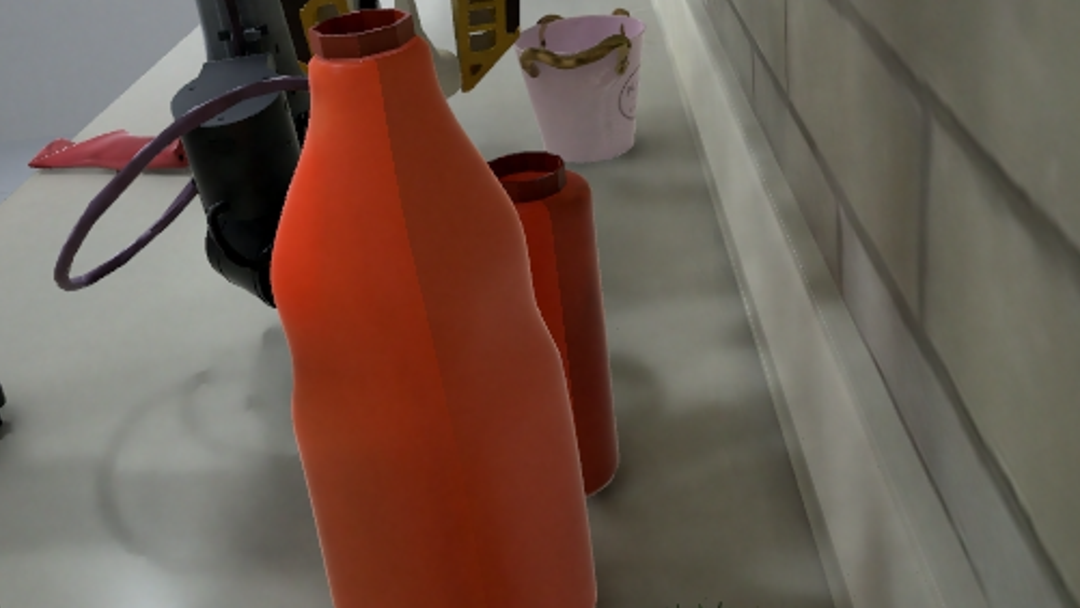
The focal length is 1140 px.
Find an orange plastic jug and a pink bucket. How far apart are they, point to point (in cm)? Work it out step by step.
Orange plastic jug: pixel (380, 173), depth ≈ 32.8 cm
Pink bucket: pixel (587, 52), depth ≈ 79.8 cm
Difference in the image plane ≈ 15.9 cm
Depth difference = 79.8 - 32.8 = 47.0 cm
Distance = √(difference in the image plane² + depth difference²) = √(15.9² + 47.0²) = 49.6 cm
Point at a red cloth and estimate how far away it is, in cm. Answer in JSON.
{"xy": [100, 152], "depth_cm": 102.1}
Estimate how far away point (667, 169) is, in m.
0.827
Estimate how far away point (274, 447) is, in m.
0.573
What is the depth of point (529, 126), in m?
0.957
